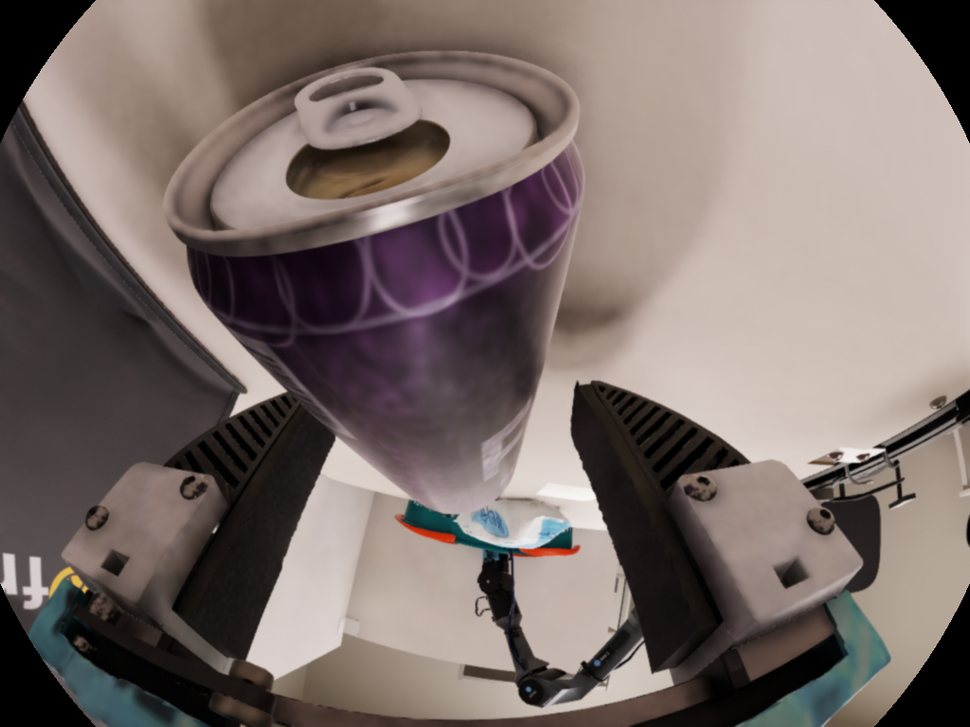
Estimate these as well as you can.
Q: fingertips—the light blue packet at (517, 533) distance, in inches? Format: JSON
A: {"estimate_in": 12.9}
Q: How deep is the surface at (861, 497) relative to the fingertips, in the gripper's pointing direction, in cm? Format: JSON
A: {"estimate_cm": 2.1}
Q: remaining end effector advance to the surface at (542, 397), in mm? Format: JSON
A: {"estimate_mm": 36}
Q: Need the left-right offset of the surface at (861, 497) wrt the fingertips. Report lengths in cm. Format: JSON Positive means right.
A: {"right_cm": 41.5}
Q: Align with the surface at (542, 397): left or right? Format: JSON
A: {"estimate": "right"}
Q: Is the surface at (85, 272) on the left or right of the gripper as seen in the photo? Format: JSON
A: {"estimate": "left"}
